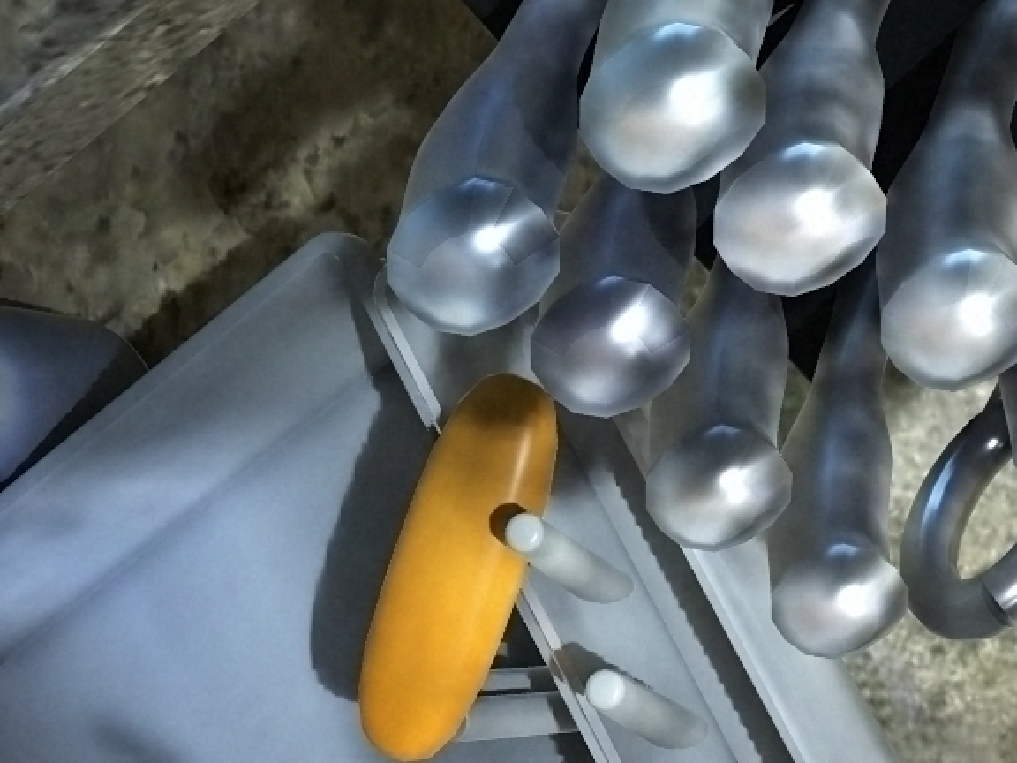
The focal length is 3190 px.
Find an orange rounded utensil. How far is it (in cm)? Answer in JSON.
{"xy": [433, 560], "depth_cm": 71.4}
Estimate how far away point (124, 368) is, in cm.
87.5
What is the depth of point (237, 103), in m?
0.880
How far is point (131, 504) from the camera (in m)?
0.833
